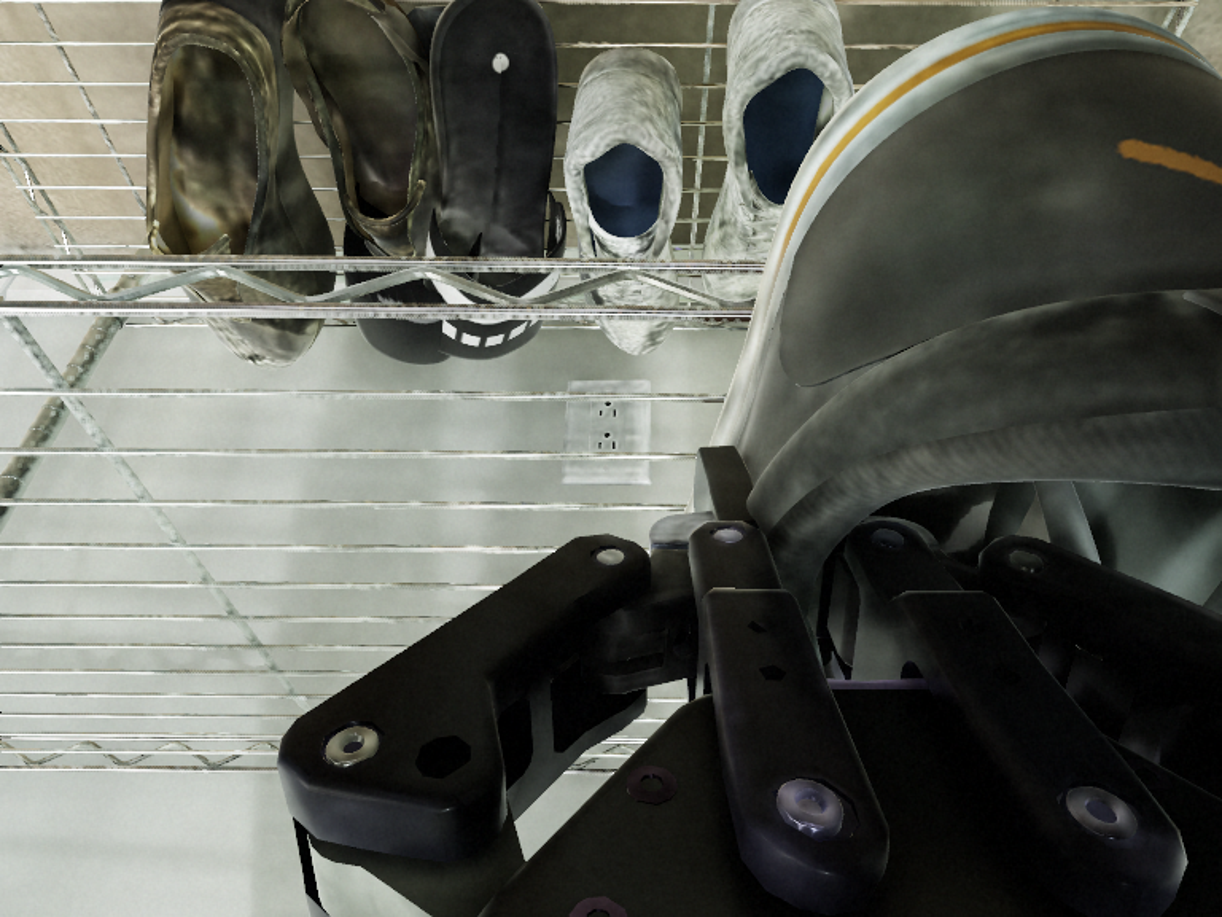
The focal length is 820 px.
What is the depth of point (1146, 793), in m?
0.07
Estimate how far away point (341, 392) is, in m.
0.25
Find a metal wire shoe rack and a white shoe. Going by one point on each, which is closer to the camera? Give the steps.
Metal wire shoe rack: pixel (323, 306), depth ≈ 22.7 cm
White shoe: pixel (635, 179), depth ≈ 66.2 cm
Comparison: 22.7 < 66.2
Answer: metal wire shoe rack
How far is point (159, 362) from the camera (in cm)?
84.9
